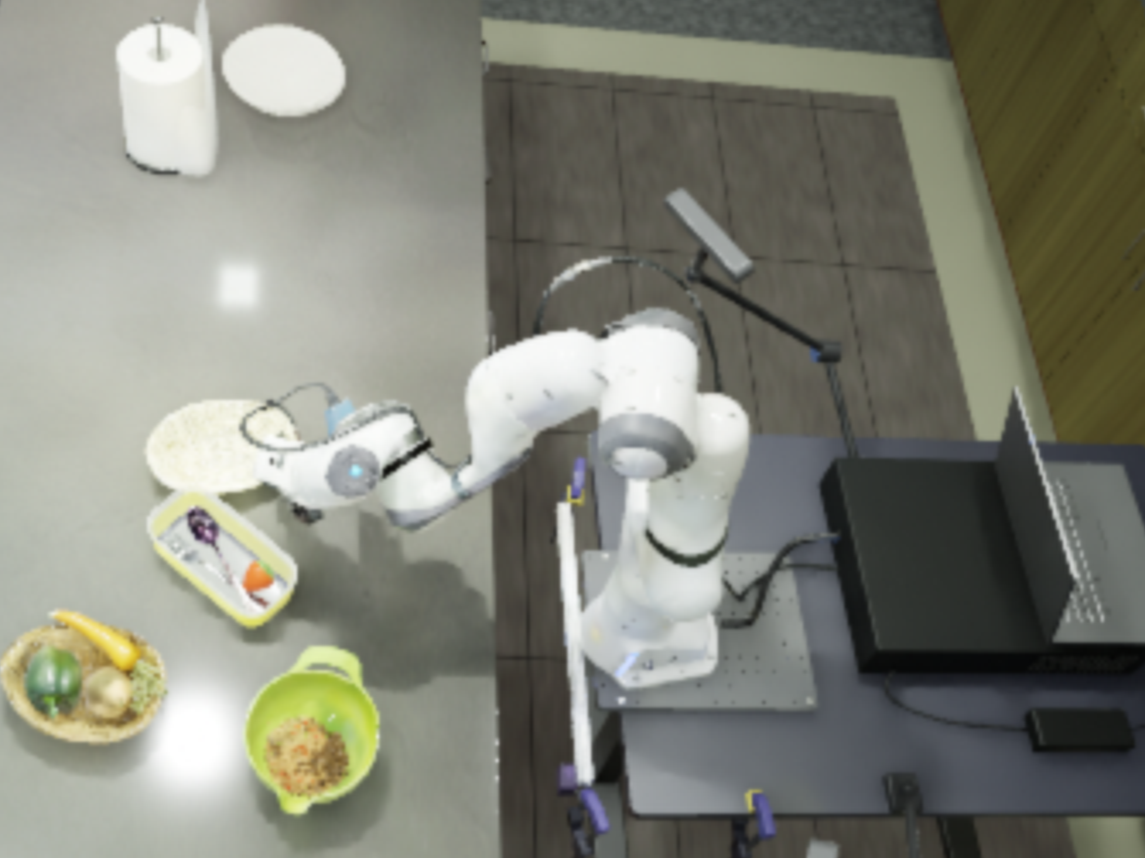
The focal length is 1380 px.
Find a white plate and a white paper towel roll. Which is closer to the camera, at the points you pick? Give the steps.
White plate: pixel (271, 76), depth ≈ 265.6 cm
White paper towel roll: pixel (176, 59), depth ≈ 235.7 cm
Compare the depths: 235.7 < 265.6
Closer: white paper towel roll
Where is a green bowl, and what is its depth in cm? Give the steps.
Position in the image: (333, 702)
Opposite edges: (287, 670), (338, 798)
Apparent span = sqrt((338 - 287)^2 + (798 - 670)^2) = 138 px
True span ≈ 19.1 cm
Depth = focal length * true span / apparent span = 1380 * 19.1 / 138 = 191.0 cm
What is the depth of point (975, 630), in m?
2.192
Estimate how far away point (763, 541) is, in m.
2.344
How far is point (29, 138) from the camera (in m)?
2.518
